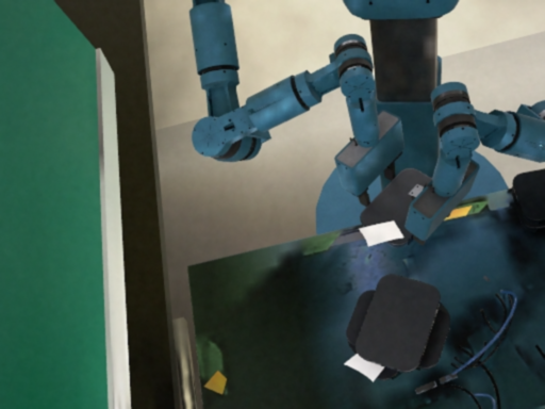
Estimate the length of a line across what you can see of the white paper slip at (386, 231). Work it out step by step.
Real size ≈ 6.7 cm
Endpoints: (364, 237), (399, 228)
Size in pixels = √((399 − 364)² + (237 − 228)²) = 36 px
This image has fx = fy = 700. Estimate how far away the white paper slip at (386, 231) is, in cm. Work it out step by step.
Depth = focal length × real size / size in pixels = 700 × 6.7 / 36 = 130.3 cm
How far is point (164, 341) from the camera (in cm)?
141.6
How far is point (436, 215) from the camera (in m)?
1.164
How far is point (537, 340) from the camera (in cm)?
124.8
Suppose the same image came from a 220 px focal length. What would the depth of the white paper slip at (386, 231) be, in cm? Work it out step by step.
Depth = focal length × real size / size in pixels = 220 × 6.7 / 36 = 40.9 cm
